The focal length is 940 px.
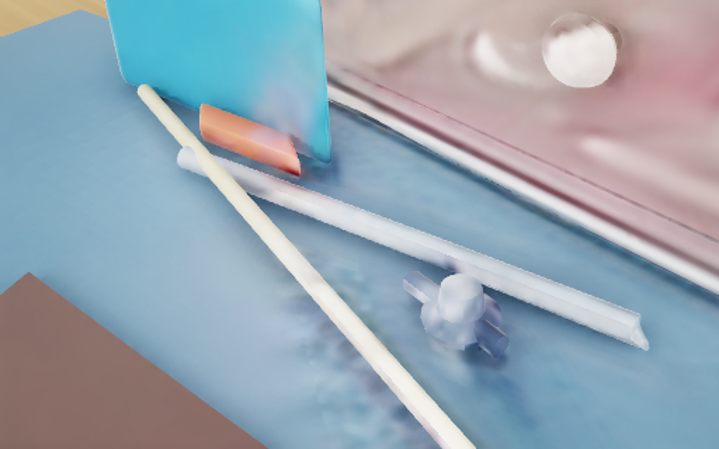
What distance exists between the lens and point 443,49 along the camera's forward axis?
29.2 centimetres

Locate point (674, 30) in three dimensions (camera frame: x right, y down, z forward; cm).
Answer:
(7.6, -4.7, 22.7)

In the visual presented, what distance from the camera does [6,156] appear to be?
317 mm

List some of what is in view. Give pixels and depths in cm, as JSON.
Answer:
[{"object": "white rod", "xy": [386, 229], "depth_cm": 26.4}, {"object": "small plastic fitting", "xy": [468, 322], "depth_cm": 22.9}, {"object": "orange eraser", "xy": [263, 136], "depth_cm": 30.3}, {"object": "chopstick", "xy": [344, 319], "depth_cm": 22.7}]

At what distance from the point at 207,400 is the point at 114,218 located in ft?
0.286

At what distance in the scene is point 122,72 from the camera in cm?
35.1

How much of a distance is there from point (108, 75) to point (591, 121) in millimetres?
196

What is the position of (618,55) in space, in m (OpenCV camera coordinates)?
(0.067, -0.044, 0.242)

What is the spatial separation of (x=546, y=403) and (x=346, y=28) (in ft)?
0.528

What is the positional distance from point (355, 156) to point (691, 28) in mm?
121

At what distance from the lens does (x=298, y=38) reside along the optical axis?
11.06 inches

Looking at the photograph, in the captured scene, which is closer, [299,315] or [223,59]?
[299,315]

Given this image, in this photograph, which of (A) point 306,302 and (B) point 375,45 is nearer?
(A) point 306,302

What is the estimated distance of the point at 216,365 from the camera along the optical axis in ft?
0.747

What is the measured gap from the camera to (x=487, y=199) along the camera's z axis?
0.291 m

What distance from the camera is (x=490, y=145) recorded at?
0.291 metres

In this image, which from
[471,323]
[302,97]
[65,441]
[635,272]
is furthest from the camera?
[302,97]

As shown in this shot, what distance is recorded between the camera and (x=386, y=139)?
320 mm
